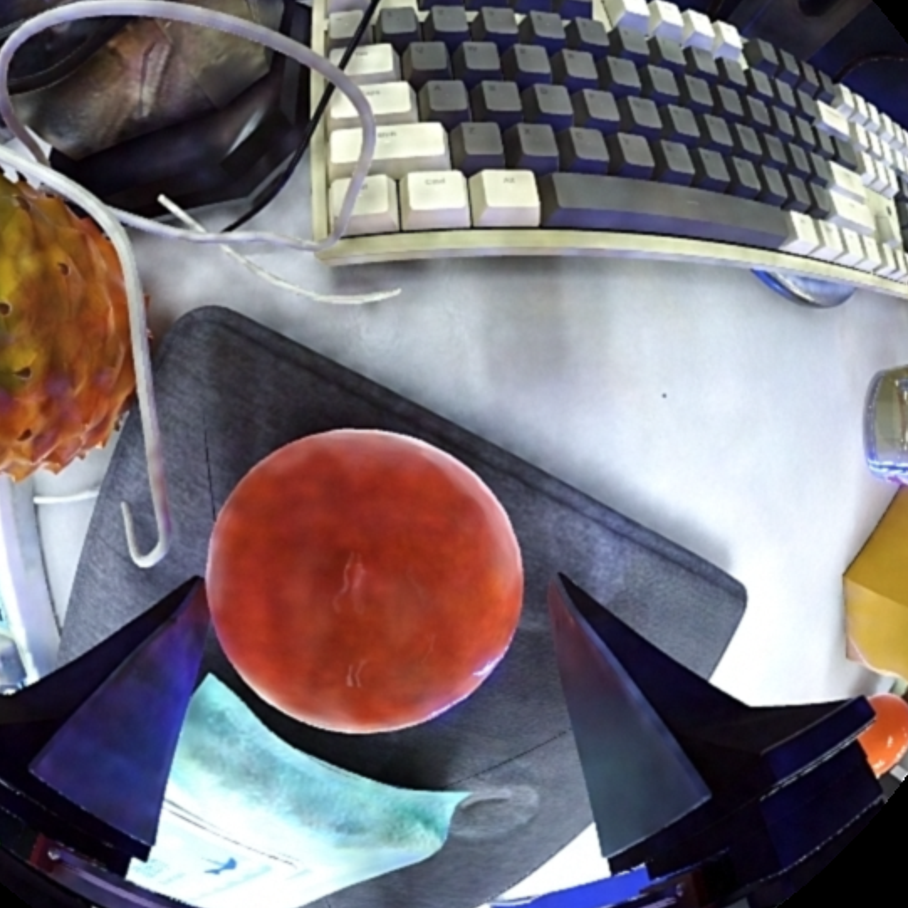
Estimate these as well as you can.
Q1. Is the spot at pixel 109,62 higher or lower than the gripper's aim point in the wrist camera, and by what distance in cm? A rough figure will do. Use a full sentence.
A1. In the eye-in-hand camera, the up/down gap between the gripper's aim and the spot at pixel 109,62 is 16 cm up.

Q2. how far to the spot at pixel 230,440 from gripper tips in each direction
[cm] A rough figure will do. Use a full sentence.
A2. Your fingertips get to the spot at pixel 230,440 if you move the hand 5 cm left, 2 cm up and 5 cm forward.

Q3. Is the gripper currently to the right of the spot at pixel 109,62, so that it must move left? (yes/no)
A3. Yes.

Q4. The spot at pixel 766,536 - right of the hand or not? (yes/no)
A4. Yes.

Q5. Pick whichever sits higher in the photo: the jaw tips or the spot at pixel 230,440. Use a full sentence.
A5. The spot at pixel 230,440 is higher in the photo.

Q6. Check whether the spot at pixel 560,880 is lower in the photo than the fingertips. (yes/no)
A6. Yes.

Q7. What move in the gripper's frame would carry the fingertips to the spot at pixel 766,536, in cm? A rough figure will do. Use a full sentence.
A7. The hand-frame displacement from the fingertips to the spot at pixel 766,536 is 19 cm right, 4 cm down and 5 cm forward.

